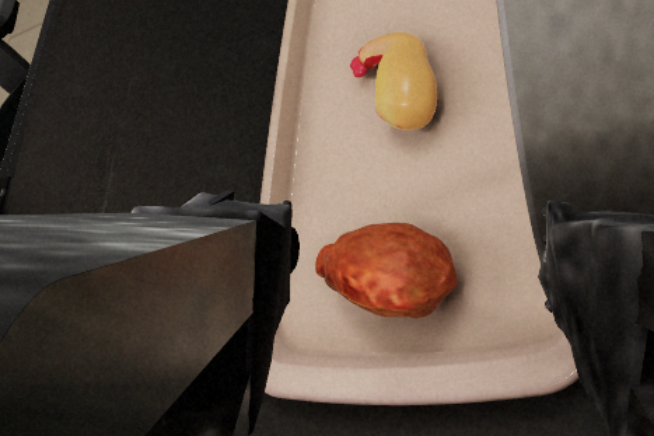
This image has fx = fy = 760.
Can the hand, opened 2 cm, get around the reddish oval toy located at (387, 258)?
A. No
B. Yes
A. No
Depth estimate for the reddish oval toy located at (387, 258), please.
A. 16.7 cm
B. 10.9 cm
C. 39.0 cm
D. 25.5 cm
D. 25.5 cm
